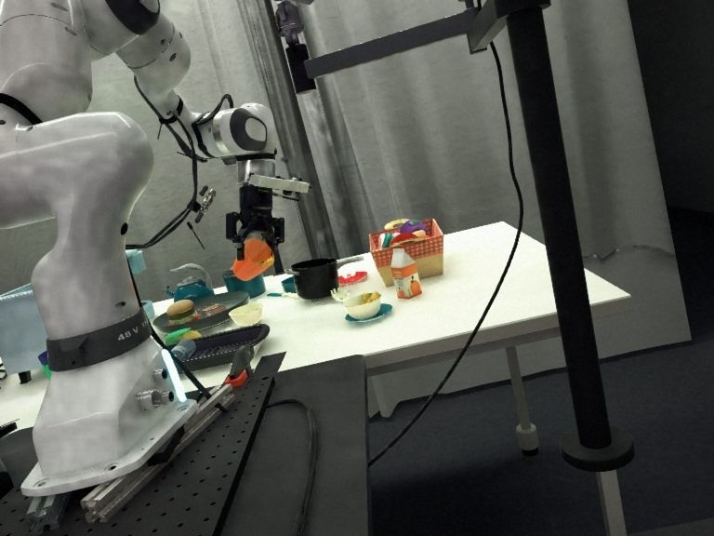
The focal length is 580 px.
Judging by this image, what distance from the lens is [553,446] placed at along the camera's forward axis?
1950 millimetres

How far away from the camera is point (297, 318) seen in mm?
1307

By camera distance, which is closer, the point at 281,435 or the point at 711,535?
the point at 281,435

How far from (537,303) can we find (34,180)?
0.794m

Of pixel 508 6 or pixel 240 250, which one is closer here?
pixel 508 6

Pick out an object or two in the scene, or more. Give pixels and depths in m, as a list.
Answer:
- black pot [313,274]: 1.376 m
- cream bowl [249,314]: 1.313 m
- toy juice carton [406,265]: 1.232 m
- orange cup [245,273]: 1.294 m
- teal toy kettle [206,288]: 1.655 m

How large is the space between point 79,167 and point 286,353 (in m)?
0.552

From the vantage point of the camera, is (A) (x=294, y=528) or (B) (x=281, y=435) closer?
(A) (x=294, y=528)

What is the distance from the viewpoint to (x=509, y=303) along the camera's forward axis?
1060 mm

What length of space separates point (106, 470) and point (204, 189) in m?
0.614

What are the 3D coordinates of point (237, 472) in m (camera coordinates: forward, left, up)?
(0.624, 0.129, -0.220)

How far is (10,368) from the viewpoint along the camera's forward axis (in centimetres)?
131.4

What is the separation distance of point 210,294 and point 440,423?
1110mm

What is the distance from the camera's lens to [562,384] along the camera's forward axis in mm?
2346

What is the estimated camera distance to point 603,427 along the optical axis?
0.516 m

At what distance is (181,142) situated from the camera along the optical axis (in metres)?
1.236

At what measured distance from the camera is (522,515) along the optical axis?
5.437 feet

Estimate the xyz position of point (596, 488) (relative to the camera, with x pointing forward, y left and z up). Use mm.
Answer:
(1697, -703, -645)
